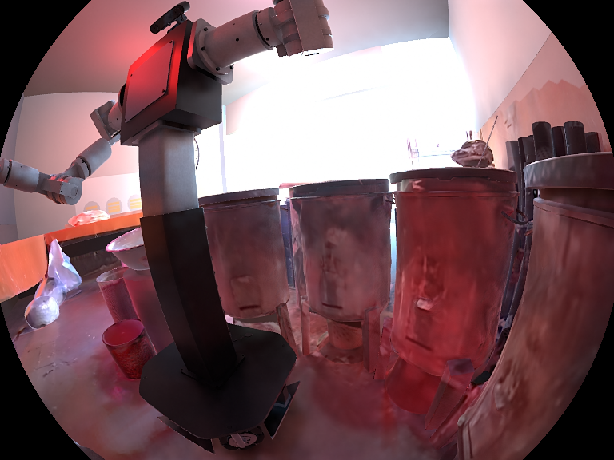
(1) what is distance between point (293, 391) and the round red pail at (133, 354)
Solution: ~78.8cm
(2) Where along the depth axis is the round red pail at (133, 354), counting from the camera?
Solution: ~67.9cm
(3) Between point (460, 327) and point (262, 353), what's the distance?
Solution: ~62.8cm
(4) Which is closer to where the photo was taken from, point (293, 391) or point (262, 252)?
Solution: Point (293, 391)
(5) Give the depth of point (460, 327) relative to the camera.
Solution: ~40.6cm
